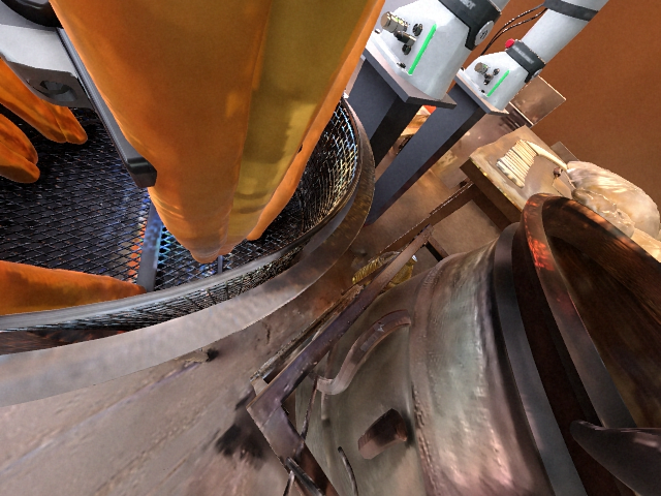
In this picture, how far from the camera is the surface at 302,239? I'd estimate 0.14 metres.
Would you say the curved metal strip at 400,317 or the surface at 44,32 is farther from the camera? It would be the curved metal strip at 400,317.
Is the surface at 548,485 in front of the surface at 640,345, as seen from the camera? yes
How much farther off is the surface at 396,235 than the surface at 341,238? My estimate is 1.35 metres.
